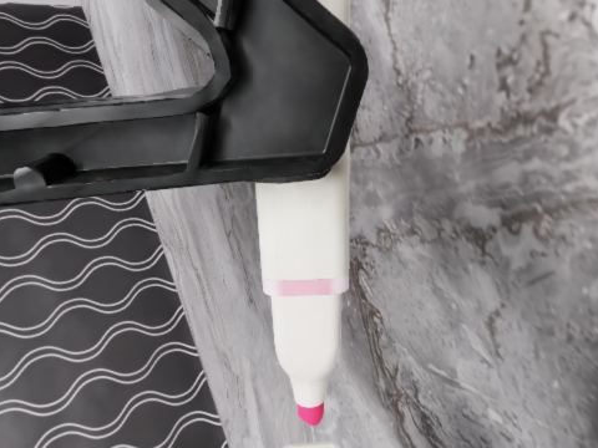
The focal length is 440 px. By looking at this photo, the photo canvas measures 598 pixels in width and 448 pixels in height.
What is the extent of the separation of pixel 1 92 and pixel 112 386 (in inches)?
15.33

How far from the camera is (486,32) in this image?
0.394 feet

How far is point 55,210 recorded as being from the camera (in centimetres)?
54.5

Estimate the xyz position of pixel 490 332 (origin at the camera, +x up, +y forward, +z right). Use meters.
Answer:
(-0.036, 0.141, 0.063)

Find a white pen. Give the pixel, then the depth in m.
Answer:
(287,249), 0.055 m

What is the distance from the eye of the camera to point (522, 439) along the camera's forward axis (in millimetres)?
138

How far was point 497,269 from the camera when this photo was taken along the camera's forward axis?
0.13 m

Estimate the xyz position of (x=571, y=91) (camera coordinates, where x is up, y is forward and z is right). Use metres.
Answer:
(0.033, 0.104, 0.067)

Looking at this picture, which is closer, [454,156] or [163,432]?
[454,156]

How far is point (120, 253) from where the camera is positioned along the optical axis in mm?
550

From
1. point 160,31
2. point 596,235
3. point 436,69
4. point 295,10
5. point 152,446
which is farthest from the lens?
point 152,446

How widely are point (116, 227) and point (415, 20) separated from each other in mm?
500

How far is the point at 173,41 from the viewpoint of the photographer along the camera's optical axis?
1.115ft

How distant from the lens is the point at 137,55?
434mm

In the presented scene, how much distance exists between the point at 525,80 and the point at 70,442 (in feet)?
1.72

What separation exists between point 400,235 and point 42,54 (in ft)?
2.08

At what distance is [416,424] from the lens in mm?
185

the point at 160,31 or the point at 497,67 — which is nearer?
the point at 497,67
